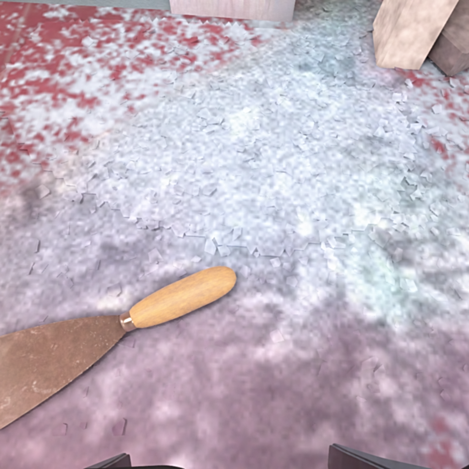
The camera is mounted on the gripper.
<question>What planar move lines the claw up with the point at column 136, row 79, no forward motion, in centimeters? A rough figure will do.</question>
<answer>left by 10 centimeters and up by 14 centimeters</answer>
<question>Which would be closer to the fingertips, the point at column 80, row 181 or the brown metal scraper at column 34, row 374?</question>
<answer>the brown metal scraper at column 34, row 374</answer>
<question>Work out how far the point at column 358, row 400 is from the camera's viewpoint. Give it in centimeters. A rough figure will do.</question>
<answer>32 centimeters</answer>
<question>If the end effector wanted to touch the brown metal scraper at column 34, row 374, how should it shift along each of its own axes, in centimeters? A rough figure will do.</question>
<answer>left by 16 centimeters, down by 9 centimeters and forward by 16 centimeters</answer>
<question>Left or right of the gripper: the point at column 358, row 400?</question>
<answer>right</answer>
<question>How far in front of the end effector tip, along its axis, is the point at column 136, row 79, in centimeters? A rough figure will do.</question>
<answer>37 centimeters</answer>
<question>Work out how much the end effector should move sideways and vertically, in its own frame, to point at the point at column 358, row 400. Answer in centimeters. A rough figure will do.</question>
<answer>right by 11 centimeters and down by 11 centimeters</answer>
